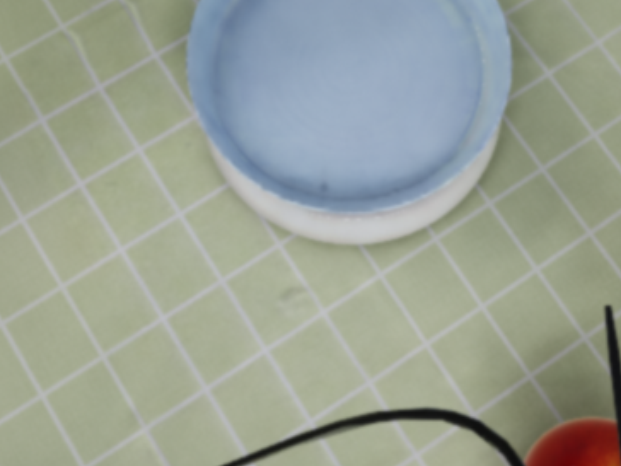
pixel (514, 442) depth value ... 473 mm.
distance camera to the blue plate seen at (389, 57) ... 497 mm.
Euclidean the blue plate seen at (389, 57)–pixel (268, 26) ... 74 mm.
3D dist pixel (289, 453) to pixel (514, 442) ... 125 mm.
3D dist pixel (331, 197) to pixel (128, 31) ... 170 mm.
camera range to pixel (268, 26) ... 503 mm.
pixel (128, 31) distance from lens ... 530 mm.
